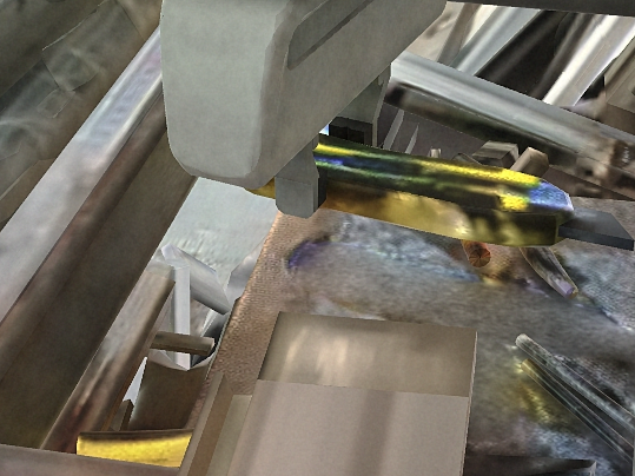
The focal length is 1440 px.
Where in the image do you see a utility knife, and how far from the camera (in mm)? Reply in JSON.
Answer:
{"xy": [528, 220], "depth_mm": 587}

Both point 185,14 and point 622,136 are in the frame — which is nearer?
point 185,14

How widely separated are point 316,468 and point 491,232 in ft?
0.831

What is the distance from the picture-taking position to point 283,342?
404mm

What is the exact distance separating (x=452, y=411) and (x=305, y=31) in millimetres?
211

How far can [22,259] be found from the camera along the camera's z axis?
1.667 feet

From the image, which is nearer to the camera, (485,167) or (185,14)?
(185,14)

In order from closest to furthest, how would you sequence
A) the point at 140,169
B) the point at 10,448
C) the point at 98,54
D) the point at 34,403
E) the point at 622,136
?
the point at 10,448
the point at 34,403
the point at 140,169
the point at 622,136
the point at 98,54

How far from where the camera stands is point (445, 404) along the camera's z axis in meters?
0.380

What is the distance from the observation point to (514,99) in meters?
1.338

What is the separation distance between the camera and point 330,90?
0.570m

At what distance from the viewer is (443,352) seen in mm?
400

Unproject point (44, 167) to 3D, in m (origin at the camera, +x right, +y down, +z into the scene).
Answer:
(-0.347, -0.089, 1.843)

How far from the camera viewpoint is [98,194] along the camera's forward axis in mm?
552

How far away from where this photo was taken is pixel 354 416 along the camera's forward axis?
376 mm

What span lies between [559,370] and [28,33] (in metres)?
1.522

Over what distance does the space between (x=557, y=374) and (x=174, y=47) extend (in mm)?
206

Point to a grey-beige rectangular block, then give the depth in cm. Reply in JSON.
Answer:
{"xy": [390, 351], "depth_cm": 40.0}

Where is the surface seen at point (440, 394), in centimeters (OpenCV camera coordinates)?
(3.3, 4.2, 38.4)
